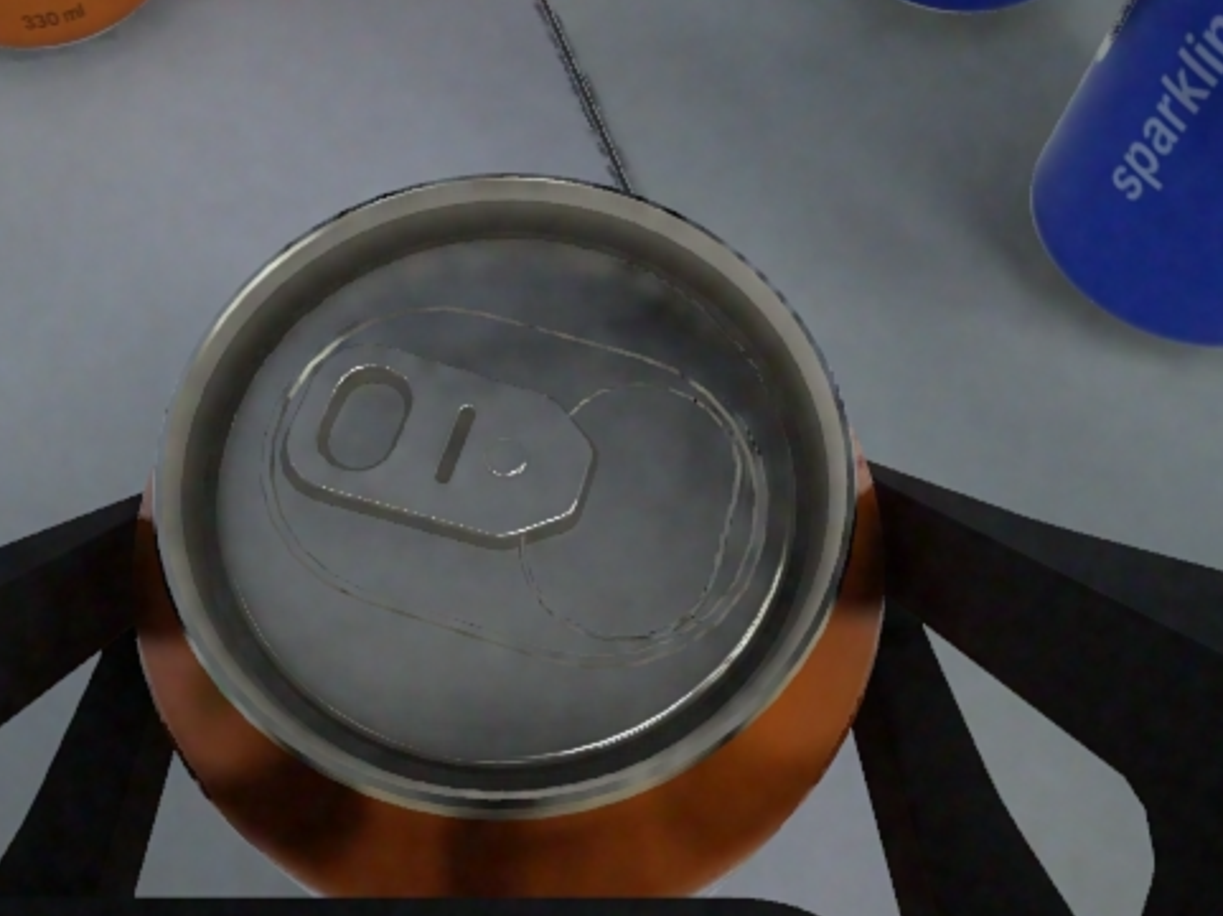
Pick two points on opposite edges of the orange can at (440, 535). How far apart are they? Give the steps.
True size ≈ 5.9 cm
Opposite edges: (135, 535), (882, 535)
Size in the image = 882 − 135 = 747 px
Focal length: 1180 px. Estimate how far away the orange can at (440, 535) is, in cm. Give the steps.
Distance from the camera = focal length × true size / size in the image = 1180 × 5.9 / 747 = 9.3 cm
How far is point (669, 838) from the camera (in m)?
0.085
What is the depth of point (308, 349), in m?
0.101
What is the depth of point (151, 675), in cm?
9.5
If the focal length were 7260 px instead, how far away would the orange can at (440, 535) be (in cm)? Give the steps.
Distance from the camera = focal length × true size / size in the image = 7260 × 5.9 / 747 = 57.3 cm
